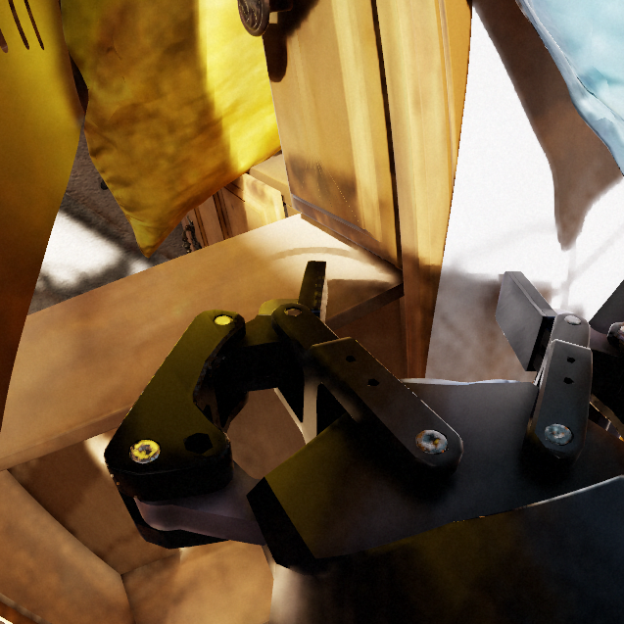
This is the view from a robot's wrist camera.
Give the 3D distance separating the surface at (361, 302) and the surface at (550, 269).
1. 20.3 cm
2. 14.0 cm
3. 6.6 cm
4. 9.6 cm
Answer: 4. 9.6 cm
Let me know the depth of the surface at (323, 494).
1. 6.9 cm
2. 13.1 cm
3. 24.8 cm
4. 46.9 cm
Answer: 1. 6.9 cm
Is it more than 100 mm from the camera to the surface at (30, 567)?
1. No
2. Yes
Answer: 2. Yes
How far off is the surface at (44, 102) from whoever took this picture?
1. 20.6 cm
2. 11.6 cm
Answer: 1. 20.6 cm
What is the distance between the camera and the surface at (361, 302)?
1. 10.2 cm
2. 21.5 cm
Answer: 2. 21.5 cm
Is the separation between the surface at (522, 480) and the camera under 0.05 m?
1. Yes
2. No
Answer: 2. No
